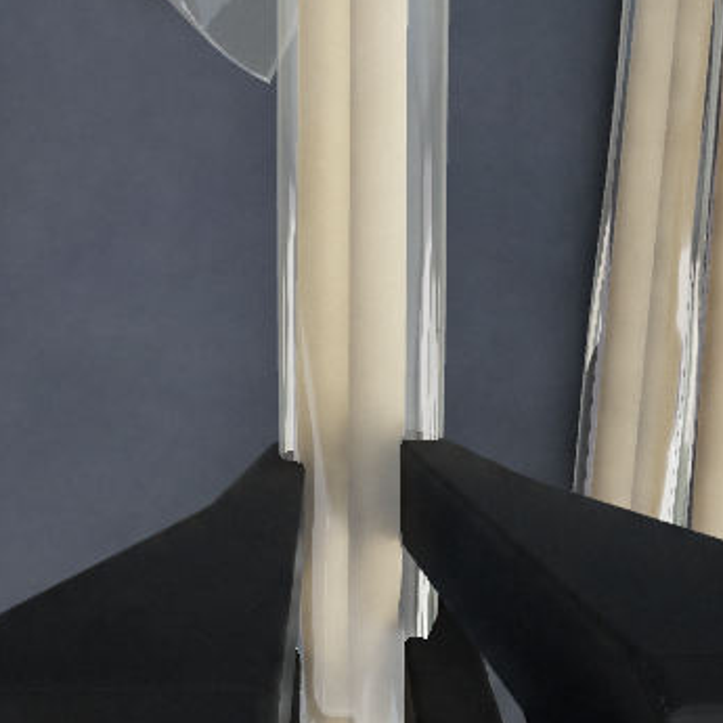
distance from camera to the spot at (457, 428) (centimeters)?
17.4
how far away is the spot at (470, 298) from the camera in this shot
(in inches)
6.8
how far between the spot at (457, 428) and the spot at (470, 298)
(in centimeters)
1.8
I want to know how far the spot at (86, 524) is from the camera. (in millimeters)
171
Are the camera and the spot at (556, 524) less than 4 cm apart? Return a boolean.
False
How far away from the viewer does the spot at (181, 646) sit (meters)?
0.061
